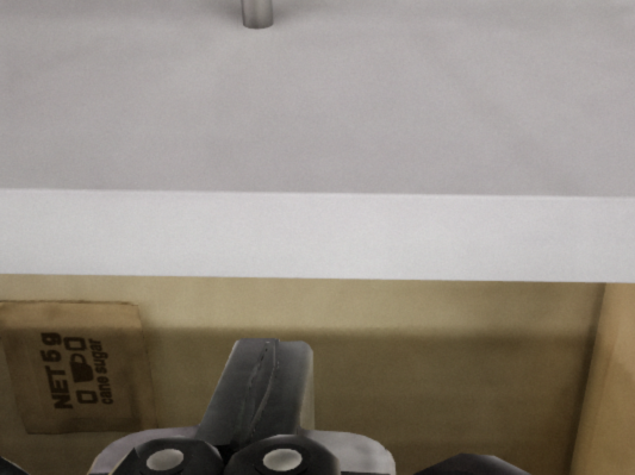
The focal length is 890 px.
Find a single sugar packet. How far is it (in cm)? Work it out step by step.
Pixel: (69, 392)
Edges: (8, 369), (149, 364)
Apparent size = √((149 - 8)² + (369 - 364)²) = 141 px
Real size ≈ 5.1 cm
Depth = focal length · real size / apparent size = 890 · 5.1 / 141 = 32.2 cm
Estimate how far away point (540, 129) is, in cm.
17.7
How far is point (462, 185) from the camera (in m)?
0.160
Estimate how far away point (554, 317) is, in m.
0.306
